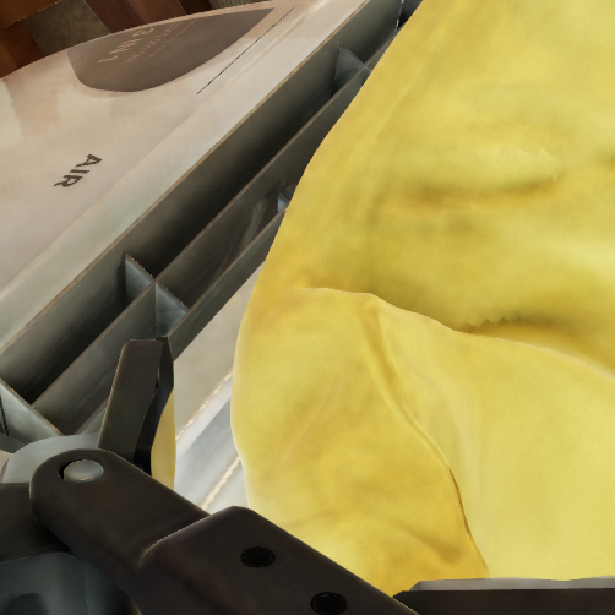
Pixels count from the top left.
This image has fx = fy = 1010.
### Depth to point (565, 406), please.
0.286 metres.

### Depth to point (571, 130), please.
0.304 metres.

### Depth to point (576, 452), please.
0.288 metres.

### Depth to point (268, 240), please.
0.480 metres.

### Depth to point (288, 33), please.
0.644 metres.

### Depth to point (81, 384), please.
0.418 metres.

